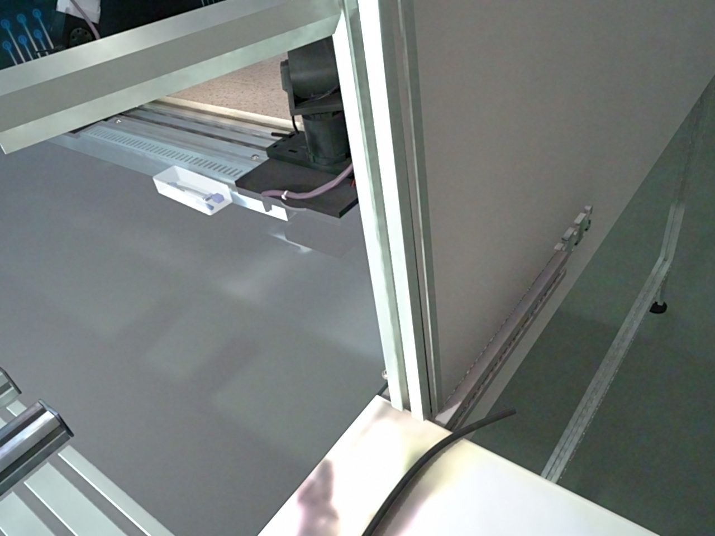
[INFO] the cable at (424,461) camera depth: 410 mm
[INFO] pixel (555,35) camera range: 433 mm
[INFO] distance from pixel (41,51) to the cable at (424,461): 1007 mm
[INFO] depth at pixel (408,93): 299 mm
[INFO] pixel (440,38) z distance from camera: 311 mm
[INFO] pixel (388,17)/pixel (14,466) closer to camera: pixel (388,17)
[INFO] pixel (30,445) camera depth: 451 mm
